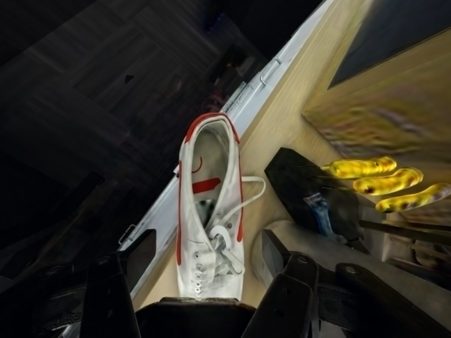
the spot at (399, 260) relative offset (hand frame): 38.0 cm right, 13.3 cm down, 17.1 cm forward
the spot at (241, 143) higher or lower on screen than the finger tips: higher
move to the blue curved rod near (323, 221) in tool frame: 14.5 cm right, 1.2 cm down, 5.7 cm forward
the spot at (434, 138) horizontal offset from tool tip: 27.1 cm right
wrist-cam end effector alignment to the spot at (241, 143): 4.9 cm right, 9.7 cm up
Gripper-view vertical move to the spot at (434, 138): up
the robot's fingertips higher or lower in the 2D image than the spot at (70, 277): higher
